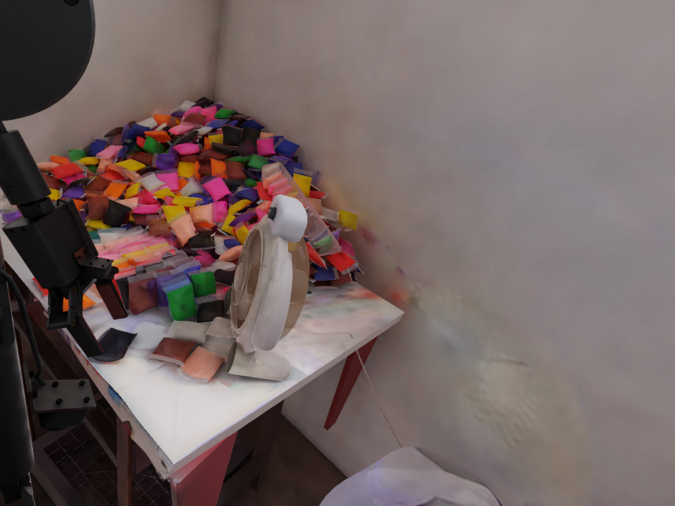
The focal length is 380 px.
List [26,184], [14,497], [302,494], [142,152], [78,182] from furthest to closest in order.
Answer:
[302,494], [142,152], [78,182], [26,184], [14,497]

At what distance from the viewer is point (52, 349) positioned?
84.0 cm

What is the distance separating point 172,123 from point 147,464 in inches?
38.49

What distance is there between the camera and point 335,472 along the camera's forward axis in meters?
1.334

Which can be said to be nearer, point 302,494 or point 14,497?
point 14,497

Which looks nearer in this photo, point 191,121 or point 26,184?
point 26,184

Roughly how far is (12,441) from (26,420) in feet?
0.035

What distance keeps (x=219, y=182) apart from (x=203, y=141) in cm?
28.5

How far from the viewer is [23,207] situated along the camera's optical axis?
0.485 meters

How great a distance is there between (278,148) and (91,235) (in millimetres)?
522

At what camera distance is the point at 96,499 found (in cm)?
107.9

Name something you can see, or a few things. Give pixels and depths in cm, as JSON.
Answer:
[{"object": "white desk fan", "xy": [285, 263], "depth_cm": 57.5}, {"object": "reddish-brown bag", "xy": [178, 352], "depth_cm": 63.6}]

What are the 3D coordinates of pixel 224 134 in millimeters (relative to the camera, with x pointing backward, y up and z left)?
(-1050, 331, 316)

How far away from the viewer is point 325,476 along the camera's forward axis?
4.301 ft

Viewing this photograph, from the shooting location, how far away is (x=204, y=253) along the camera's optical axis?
861 millimetres

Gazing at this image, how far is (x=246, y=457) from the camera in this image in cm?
117.8

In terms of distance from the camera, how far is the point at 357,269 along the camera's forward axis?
1.016 meters

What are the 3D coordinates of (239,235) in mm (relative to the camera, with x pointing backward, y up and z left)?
(-850, 40, 222)
